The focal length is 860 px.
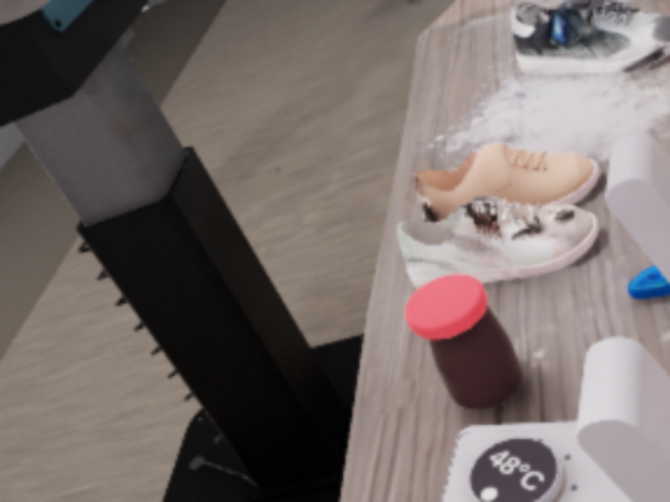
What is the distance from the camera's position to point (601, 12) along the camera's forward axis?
34.84 inches

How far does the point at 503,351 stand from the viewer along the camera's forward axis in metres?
0.570

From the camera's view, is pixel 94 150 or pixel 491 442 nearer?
pixel 491 442

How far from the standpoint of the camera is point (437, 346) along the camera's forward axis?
56.8 centimetres

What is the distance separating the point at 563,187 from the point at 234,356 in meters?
0.575

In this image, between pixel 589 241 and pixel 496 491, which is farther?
pixel 589 241

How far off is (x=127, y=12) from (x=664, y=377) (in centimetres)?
89.3

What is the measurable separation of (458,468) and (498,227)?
0.852 feet

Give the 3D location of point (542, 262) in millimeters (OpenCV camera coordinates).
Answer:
(162, 9, 674)

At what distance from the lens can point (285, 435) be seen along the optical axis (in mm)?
1238

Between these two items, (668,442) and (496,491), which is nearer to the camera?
(668,442)

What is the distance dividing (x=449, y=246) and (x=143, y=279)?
1.737ft

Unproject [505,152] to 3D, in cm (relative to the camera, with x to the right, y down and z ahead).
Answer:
(14.6, -8.4, 74.5)

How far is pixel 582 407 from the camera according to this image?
279 mm

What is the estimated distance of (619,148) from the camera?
1.267 ft

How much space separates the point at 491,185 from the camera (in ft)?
2.429

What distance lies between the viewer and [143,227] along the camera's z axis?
1.050 m
